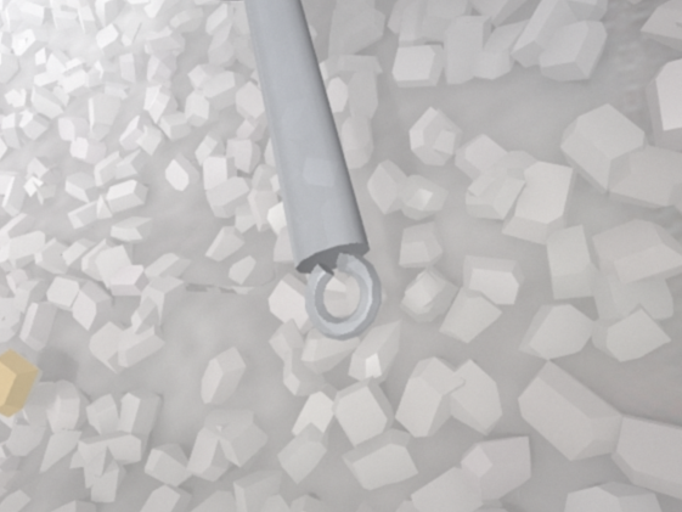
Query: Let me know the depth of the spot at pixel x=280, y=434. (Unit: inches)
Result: Its depth is about 3.6 inches.
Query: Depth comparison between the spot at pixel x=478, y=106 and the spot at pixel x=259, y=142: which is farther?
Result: I think the spot at pixel x=259, y=142.
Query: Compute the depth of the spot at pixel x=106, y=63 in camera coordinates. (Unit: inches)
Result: Estimated at 6.5 inches.
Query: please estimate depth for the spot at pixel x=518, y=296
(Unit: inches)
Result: Its depth is about 3.1 inches.
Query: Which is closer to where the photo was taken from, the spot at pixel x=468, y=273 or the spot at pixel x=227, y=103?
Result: Closer: the spot at pixel x=468, y=273
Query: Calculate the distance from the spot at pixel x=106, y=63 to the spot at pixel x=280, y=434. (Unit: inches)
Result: Estimated: 6.3 inches.
